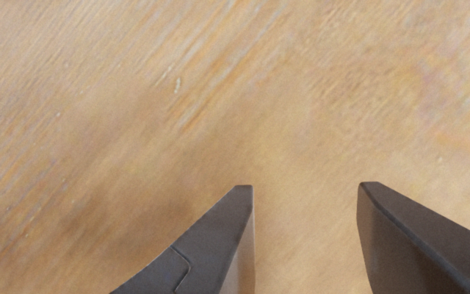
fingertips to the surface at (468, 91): 0.078 meters
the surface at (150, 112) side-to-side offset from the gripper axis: left 0.047 meters
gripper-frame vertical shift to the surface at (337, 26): up 0.028 meters
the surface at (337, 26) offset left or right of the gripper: right 0.015 meters
